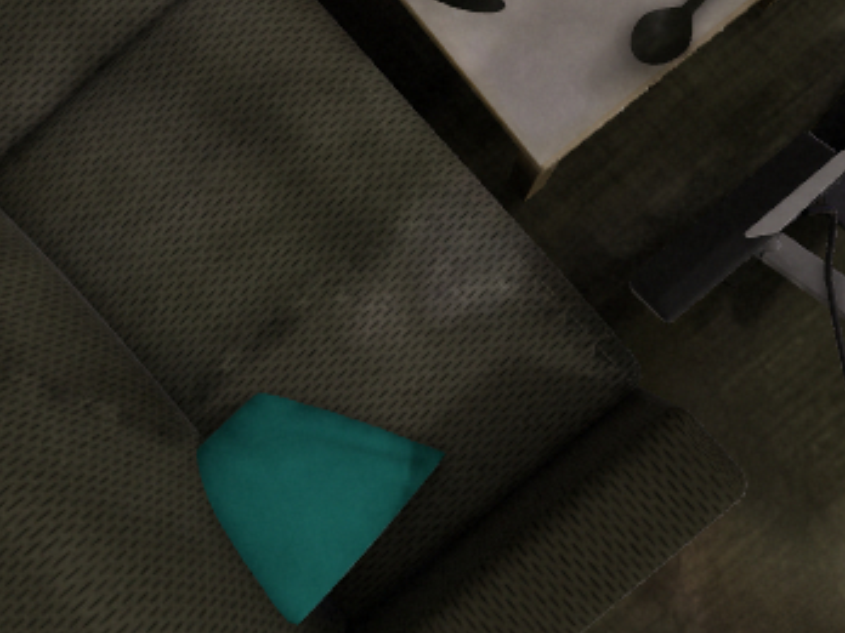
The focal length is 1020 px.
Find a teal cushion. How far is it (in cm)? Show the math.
Location: (275, 512)
Edge pixels: (233, 414), (372, 542)
Span in the image = sqrt((372 - 233)^2 + (542 - 414)^2) = 189 px
Physical span: about 23.4 cm
Distance = focal length * physical span / span in the image = 1020 * 23.4 / 189 = 126.3 cm
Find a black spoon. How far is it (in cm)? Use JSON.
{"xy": [661, 25], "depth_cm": 127.5}
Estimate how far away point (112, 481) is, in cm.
109.8
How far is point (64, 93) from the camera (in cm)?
137.1
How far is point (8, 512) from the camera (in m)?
1.000
